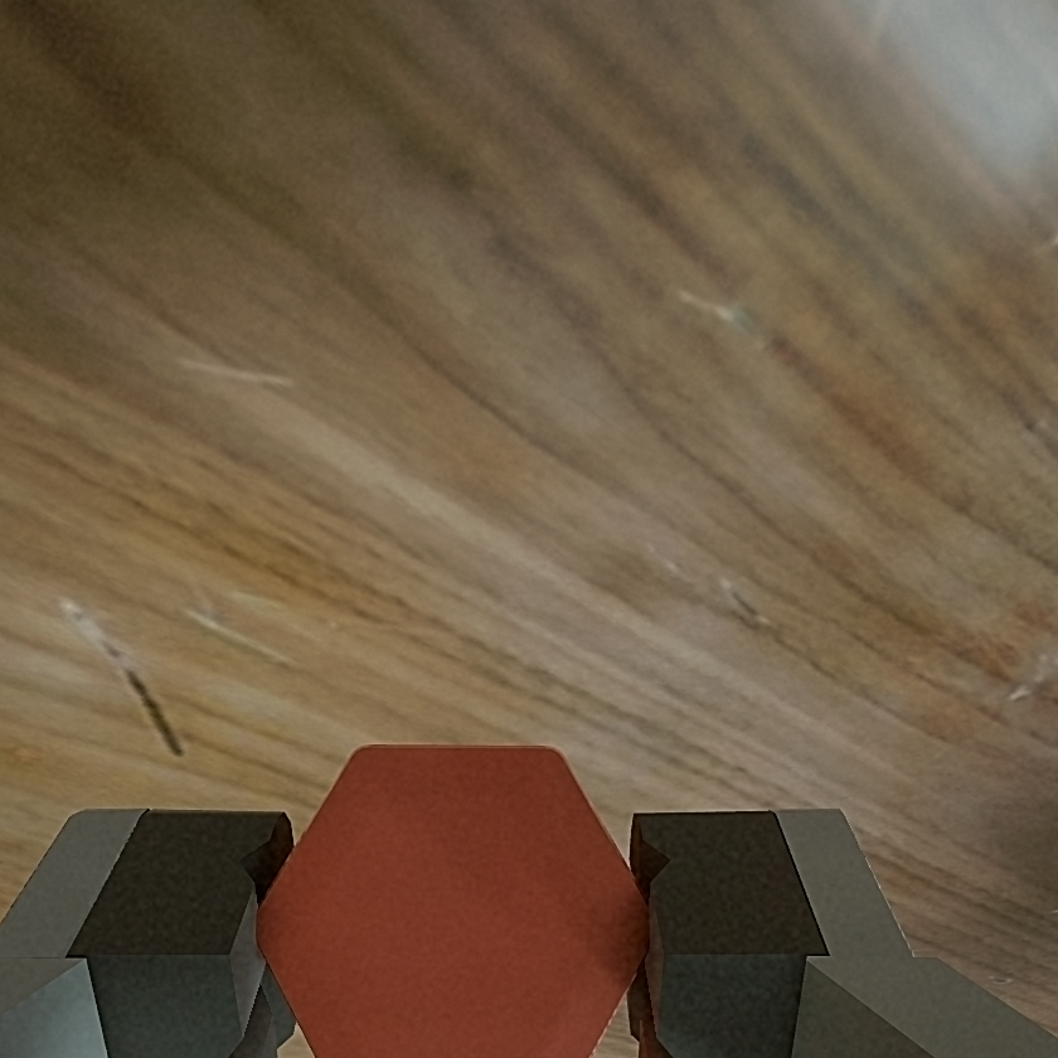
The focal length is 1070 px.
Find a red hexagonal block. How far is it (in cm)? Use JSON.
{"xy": [396, 899], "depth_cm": 6.8}
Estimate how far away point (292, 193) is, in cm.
12.2
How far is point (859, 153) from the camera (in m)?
0.126
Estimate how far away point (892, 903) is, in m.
0.254
